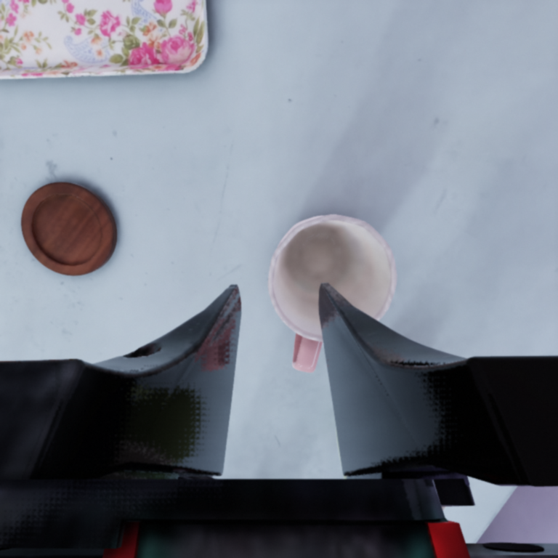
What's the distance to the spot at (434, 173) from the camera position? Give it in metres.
~0.288 metres
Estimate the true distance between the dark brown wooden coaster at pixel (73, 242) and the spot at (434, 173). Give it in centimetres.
~35.7 centimetres
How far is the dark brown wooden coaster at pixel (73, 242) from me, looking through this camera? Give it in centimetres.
~30.2 centimetres
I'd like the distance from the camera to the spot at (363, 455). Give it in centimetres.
~8.2 centimetres
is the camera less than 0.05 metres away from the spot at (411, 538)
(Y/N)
Y
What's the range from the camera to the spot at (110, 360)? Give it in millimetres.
~67 millimetres
